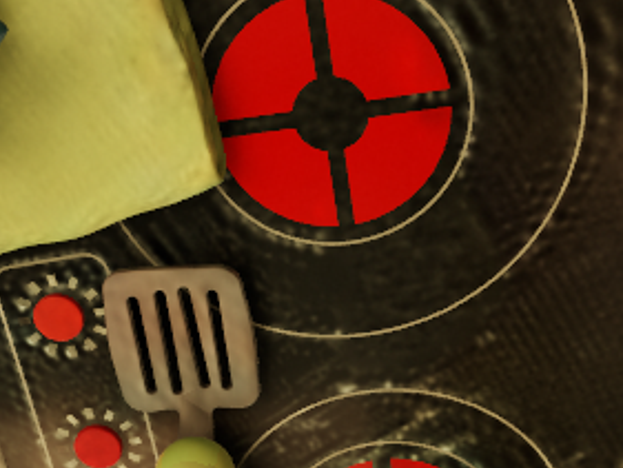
Estimate the real-world distance between the point at 402,129 and the point at 482,353. I need it in centimetres.
5.8
How far is the point at 162,424 from where the picture was taken, in centimetres?
21.9
Where along the depth axis is the point at 85,438, counting from the camera, in centimetres?
21.9
Tell me the distance between the camera and the point at 402,129. I need it in centimetres.
18.8
What's the depth to the point at 482,353, in centimetres?
20.8
If I'm looking through this camera, how far away is the point at 154,291, in centimetres?
19.7
Is the point at 145,147 more remote from the camera than the point at 267,446?
No
